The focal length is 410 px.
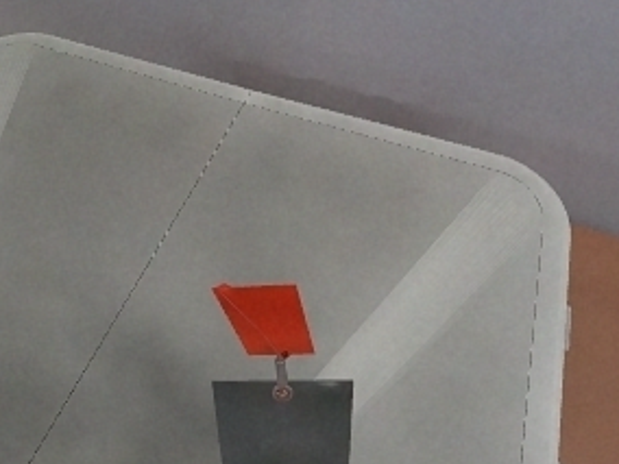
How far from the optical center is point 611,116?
458mm

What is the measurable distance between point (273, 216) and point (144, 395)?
0.467 feet

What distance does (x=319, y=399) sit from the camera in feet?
0.420

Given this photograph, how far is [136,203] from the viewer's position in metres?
0.300

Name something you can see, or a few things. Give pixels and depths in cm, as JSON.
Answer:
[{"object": "metal plate", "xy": [266, 436], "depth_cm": 13.4}]

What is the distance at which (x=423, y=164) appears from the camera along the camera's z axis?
32.8 centimetres

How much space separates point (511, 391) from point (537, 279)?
0.078 m

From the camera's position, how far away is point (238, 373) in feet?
0.799

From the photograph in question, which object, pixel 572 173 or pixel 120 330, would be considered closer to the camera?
pixel 120 330

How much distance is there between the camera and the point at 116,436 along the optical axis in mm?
224

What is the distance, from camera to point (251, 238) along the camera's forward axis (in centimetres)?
29.0

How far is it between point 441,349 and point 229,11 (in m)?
0.445

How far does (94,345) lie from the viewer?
24.8 cm

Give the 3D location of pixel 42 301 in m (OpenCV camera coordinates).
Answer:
(-0.176, 0.047, 0.259)

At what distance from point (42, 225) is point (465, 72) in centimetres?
43.8

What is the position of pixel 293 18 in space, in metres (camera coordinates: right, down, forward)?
(-0.022, -0.241, 0.474)
